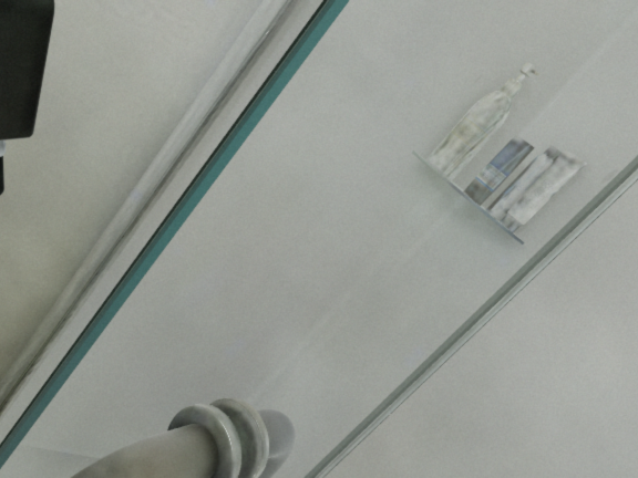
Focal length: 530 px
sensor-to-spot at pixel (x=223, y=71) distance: 102 centimeters
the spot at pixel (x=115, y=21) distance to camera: 90 centimeters
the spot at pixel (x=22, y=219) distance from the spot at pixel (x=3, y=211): 4 centimeters
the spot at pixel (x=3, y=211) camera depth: 102 centimeters
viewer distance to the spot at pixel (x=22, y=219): 104 centimeters
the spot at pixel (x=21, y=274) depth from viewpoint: 111 centimeters
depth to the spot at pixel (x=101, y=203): 108 centimeters
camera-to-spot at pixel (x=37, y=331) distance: 120 centimeters
